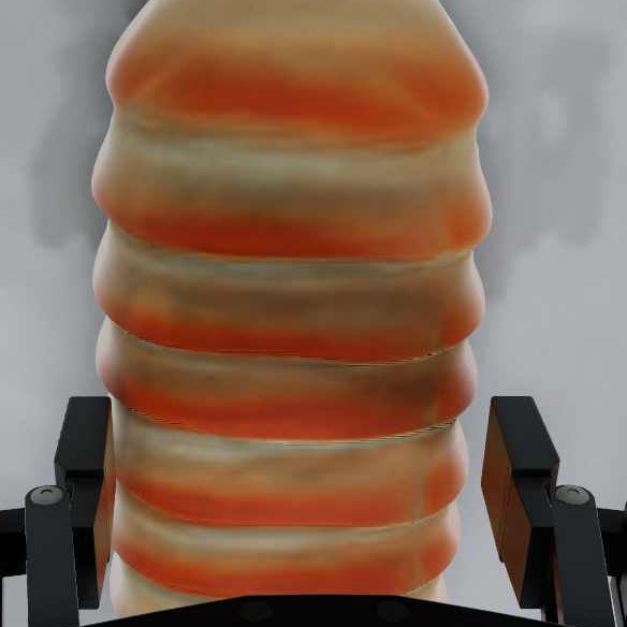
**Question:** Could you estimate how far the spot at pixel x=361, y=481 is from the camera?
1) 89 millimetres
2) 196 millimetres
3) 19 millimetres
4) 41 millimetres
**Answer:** 2)

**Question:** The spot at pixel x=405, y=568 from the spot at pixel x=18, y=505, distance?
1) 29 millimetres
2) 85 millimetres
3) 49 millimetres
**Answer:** 2)

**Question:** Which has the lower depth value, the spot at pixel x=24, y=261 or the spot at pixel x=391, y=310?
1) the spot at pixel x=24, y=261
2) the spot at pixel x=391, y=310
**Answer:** 2)

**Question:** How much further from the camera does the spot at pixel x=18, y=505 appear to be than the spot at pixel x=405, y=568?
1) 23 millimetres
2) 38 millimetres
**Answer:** 2)

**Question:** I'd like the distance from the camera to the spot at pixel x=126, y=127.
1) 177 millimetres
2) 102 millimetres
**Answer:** 1)

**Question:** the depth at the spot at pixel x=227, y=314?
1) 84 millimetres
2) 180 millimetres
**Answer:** 2)

